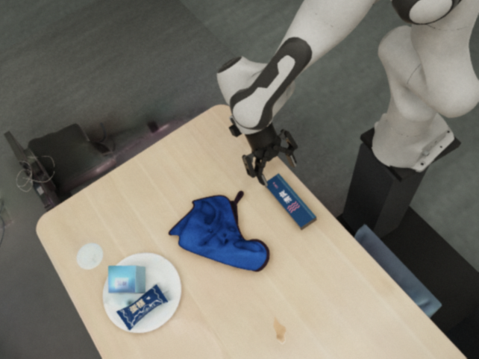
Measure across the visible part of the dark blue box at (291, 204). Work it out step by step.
Physical size: about 16.4 cm
Edge pixels: (270, 179), (309, 224)
Size in pixels = sqrt((309 - 270)^2 + (224 - 179)^2) = 60 px
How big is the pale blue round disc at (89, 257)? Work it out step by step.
Physical size: about 7.3 cm
Edge pixels: (89, 243), (89, 269)
Size in pixels = 269 - 243 = 26 px
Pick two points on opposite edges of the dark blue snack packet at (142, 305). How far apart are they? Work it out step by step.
Physical size: about 12.0 cm
Edge pixels: (122, 320), (162, 292)
Size in pixels = sqrt((162 - 122)^2 + (320 - 292)^2) = 49 px
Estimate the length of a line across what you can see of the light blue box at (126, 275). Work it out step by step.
Physical size: about 6.8 cm
Edge pixels: (126, 265), (126, 294)
Size in pixels = 294 - 265 = 29 px
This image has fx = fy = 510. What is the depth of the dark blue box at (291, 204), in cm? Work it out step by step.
Distance from the camera = focal length * physical size / size in pixels = 510 * 16.4 / 60 = 139.4 cm
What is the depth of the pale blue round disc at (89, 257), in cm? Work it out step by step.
Distance from the camera = focal length * physical size / size in pixels = 510 * 7.3 / 26 = 143.2 cm
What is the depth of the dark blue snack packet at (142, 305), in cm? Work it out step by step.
Distance from the camera = focal length * physical size / size in pixels = 510 * 12.0 / 49 = 124.9 cm
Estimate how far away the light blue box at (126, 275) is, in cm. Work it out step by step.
Distance from the camera = focal length * physical size / size in pixels = 510 * 6.8 / 29 = 119.6 cm
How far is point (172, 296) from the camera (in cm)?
130.4
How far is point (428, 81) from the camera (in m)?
1.08
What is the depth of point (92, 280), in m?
1.37
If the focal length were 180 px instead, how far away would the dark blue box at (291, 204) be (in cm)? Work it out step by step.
Distance from the camera = focal length * physical size / size in pixels = 180 * 16.4 / 60 = 49.2 cm
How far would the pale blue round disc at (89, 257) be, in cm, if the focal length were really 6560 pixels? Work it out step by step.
Distance from the camera = focal length * physical size / size in pixels = 6560 * 7.3 / 26 = 1841.8 cm
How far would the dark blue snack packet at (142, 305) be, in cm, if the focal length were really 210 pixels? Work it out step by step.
Distance from the camera = focal length * physical size / size in pixels = 210 * 12.0 / 49 = 51.4 cm
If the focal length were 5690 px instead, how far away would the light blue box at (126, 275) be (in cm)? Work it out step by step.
Distance from the camera = focal length * physical size / size in pixels = 5690 * 6.8 / 29 = 1334.2 cm
